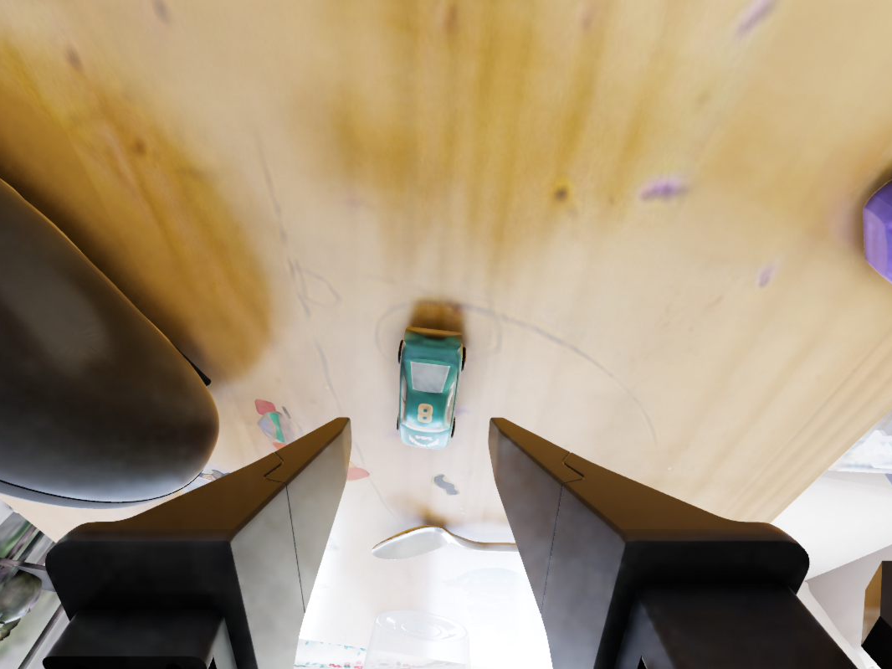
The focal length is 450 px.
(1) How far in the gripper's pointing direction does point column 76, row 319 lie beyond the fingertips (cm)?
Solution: 1.2 centimeters
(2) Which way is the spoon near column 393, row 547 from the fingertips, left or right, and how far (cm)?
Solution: 1.4 centimeters to the left
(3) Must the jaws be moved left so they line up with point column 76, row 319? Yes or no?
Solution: yes
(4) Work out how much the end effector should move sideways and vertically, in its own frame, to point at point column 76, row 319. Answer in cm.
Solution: 10.7 centimeters to the left; 3.1 centimeters up
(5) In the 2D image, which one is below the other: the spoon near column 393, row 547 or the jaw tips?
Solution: the spoon near column 393, row 547
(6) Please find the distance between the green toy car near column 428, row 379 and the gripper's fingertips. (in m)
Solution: 0.026 meters
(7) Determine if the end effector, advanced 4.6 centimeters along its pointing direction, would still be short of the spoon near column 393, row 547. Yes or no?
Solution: yes
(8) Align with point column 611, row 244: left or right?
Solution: right
